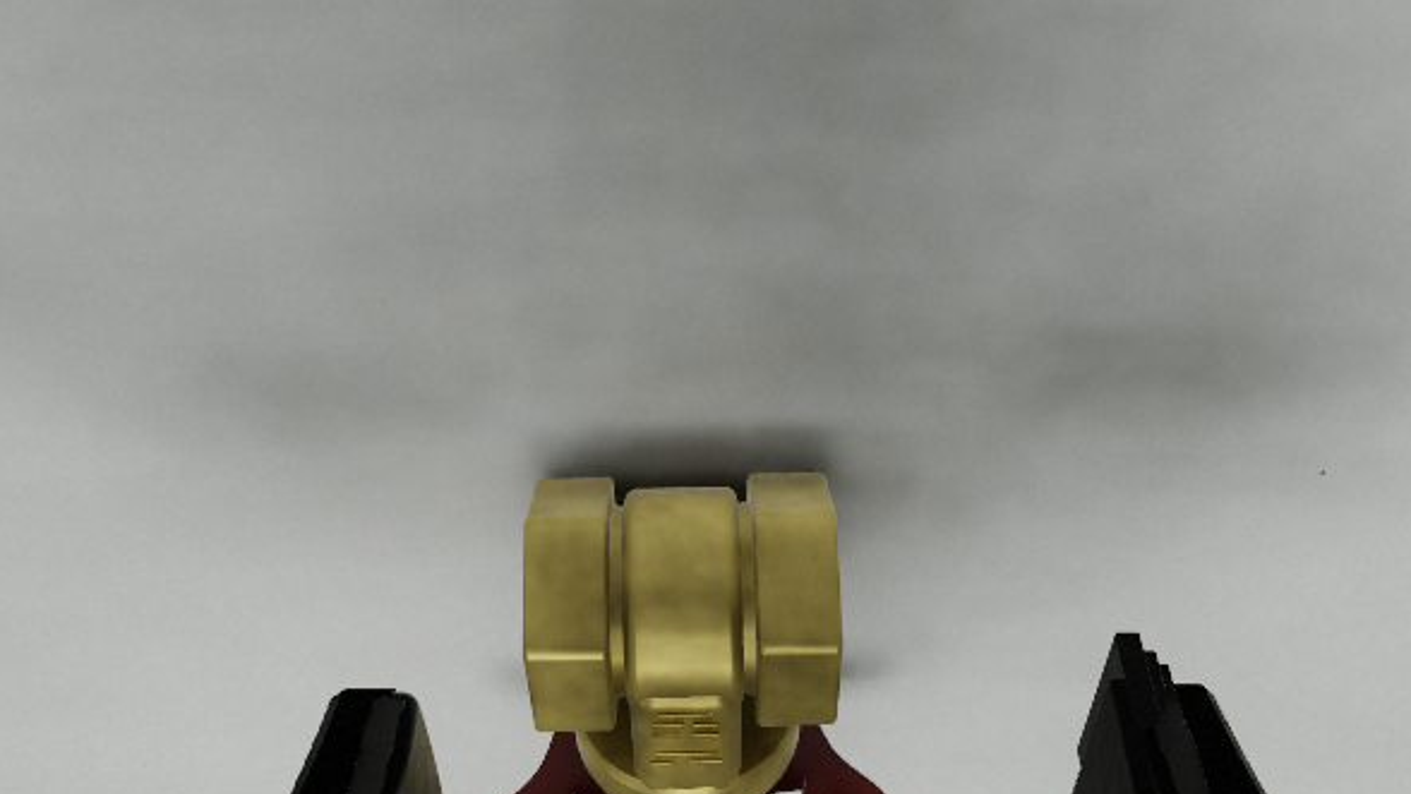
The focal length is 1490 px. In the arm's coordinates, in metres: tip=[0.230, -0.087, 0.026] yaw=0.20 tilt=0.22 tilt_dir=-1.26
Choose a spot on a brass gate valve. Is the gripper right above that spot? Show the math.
Brass gate valve: pixel (665, 728)
Where the gripper would land: (750, 363)
Error right in the picture ≈ -0.008 m
Error up in the picture ≈ -0.026 m
Picture right, in the arm's axes = (cos(yaw), sin(yaw)) = (cos(0.20), sin(0.20)) = (0.980, 0.199)
Picture up, in the arm's axes = (-sin(yaw), cos(yaw)) = (-0.199, 0.980)
Move = error right · picture right + error up · picture up = -0.008 · (0.980, 0.199) + (-0.026) · (-0.199, 0.980) = (-0.003, -0.027) m
Goal = tip + move = (0.230, -0.087) + (-0.003, -0.027) = (0.227, -0.114) m
Length of the move = √((-0.003)² + (-0.027)²) = 0.027 m
Lined up (within 0.02 m)? 0.027 ≥ 0.02, so no
